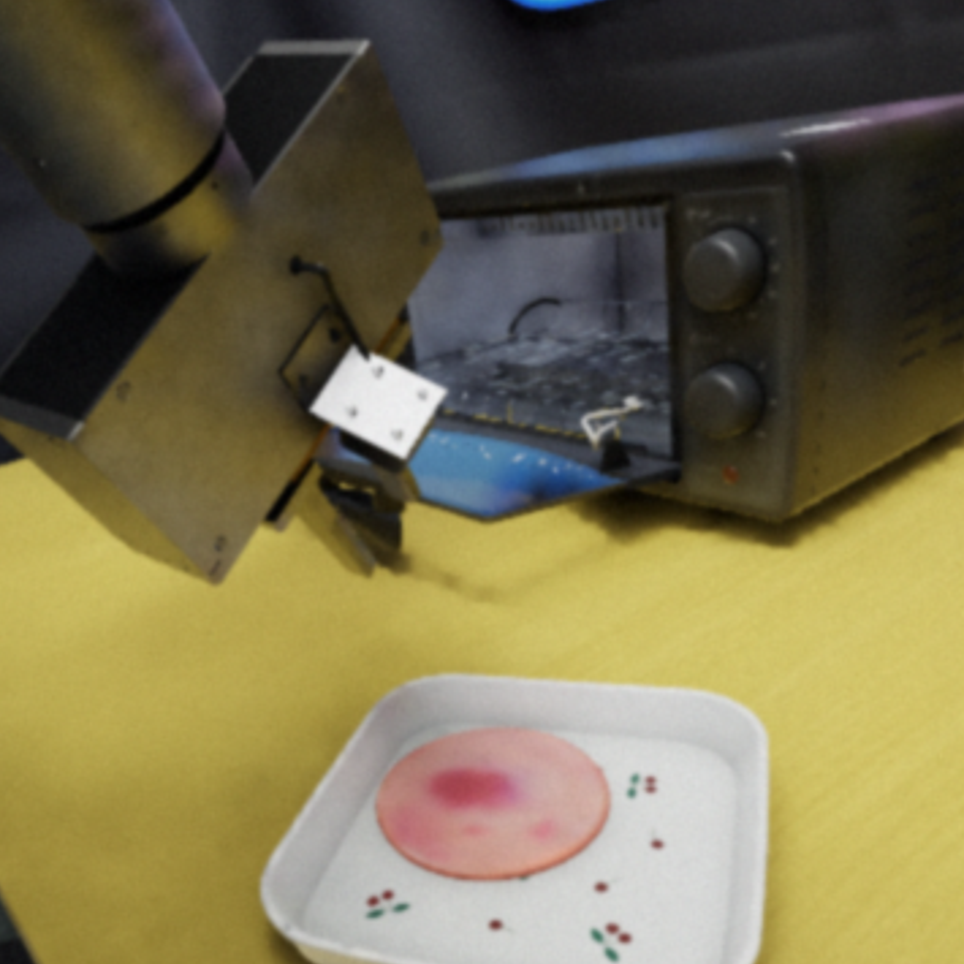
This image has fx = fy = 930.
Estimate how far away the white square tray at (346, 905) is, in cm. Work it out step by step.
Physical size ≈ 14.8 cm
Edge pixels: (285, 838), (765, 869)
Apparent size = √((765 - 285)² + (869 - 838)²) = 481 px
Distance = focal length · physical size / apparent size = 930 · 14.8 / 481 = 28.6 cm
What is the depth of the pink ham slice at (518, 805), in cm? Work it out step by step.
Physical size ≈ 8.4 cm
Edge pixels: (374, 805), (610, 805)
Apparent size = 610 - 374 = 236 px
Distance = focal length · physical size / apparent size = 930 · 8.4 / 236 = 33.1 cm
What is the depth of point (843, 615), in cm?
42.0
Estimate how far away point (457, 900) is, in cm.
29.4
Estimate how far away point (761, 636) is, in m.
0.414
